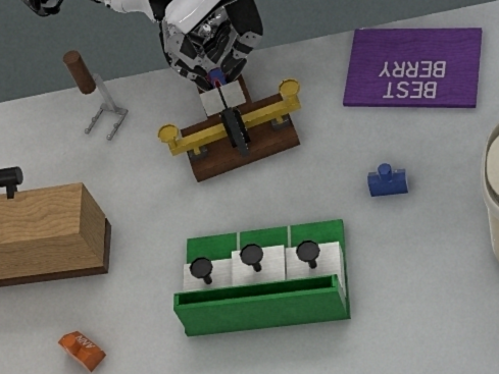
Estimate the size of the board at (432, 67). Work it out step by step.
Real size ≈ 15.1 cm
Edge pixels: (348, 67), (479, 67)
Apparent size = 479 - 348 = 131 px
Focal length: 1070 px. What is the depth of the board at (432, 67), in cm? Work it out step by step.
Depth = focal length × real size / apparent size = 1070 × 15.1 / 131 = 123.3 cm
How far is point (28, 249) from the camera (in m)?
1.15
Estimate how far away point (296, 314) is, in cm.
107.8
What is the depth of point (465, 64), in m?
1.23
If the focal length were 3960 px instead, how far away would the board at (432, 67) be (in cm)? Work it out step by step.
Depth = focal length × real size / apparent size = 3960 × 15.1 / 131 = 456.5 cm
